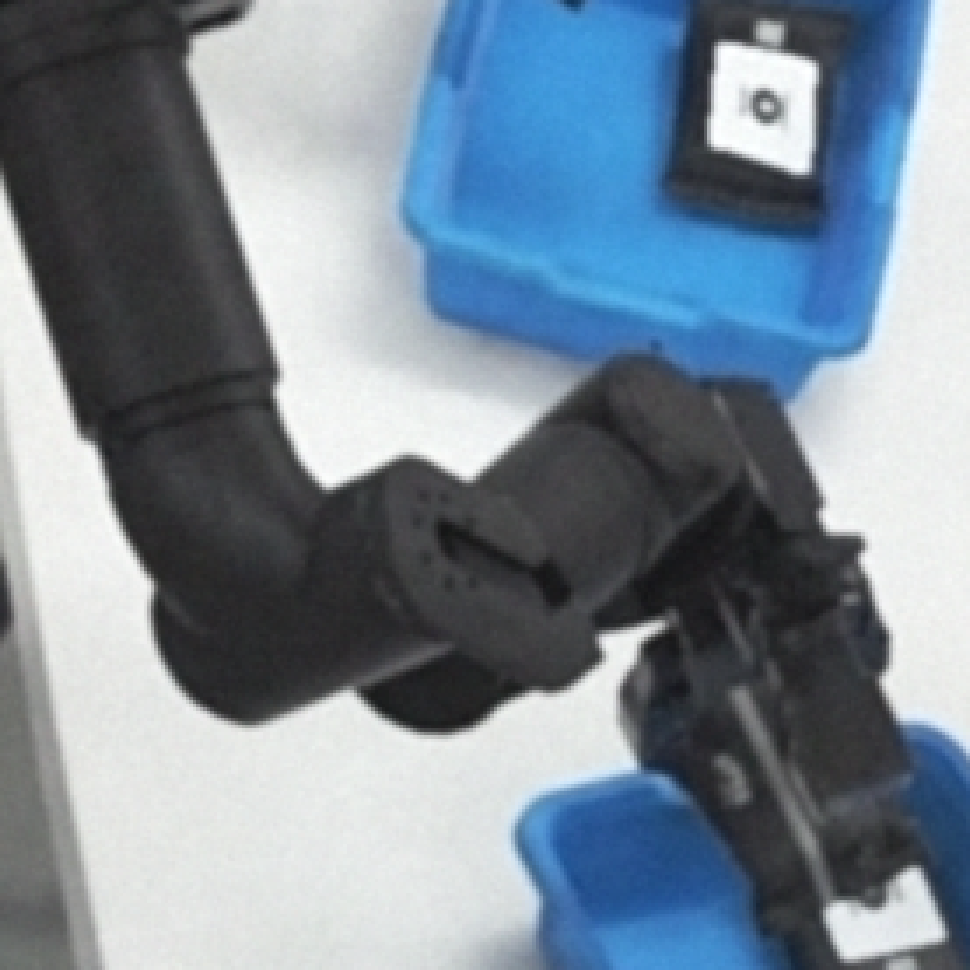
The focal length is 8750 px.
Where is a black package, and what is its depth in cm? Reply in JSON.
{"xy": [782, 141], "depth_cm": 442.3}
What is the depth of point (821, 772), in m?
3.737
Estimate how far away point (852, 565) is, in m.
3.852
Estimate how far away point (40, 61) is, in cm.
341.6
